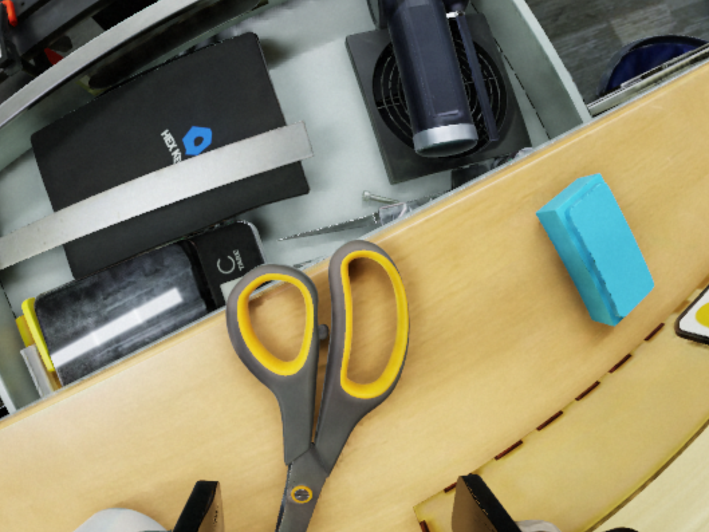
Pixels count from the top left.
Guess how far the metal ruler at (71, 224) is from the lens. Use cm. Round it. 29
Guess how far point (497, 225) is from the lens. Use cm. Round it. 20
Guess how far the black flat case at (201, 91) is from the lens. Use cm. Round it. 29
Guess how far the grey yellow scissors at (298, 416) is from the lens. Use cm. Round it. 18
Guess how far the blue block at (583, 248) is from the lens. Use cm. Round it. 18
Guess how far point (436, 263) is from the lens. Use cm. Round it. 20
